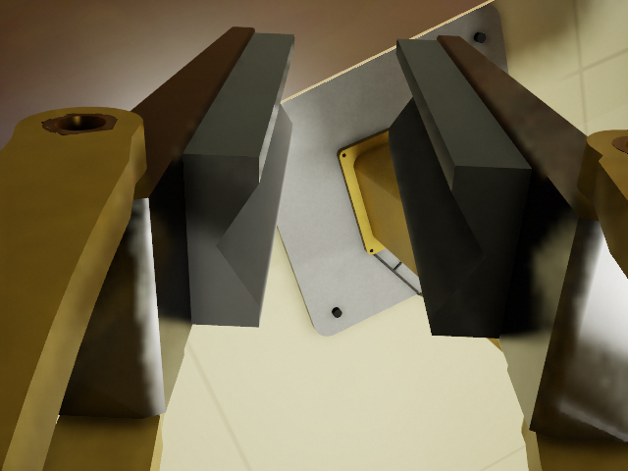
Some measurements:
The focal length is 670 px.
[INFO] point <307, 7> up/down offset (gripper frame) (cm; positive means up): 0.4
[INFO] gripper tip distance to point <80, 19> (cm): 9.1
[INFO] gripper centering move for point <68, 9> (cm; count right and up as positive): [-7.2, 0.7]
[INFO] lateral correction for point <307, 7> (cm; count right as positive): -1.0
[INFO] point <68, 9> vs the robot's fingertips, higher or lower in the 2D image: higher
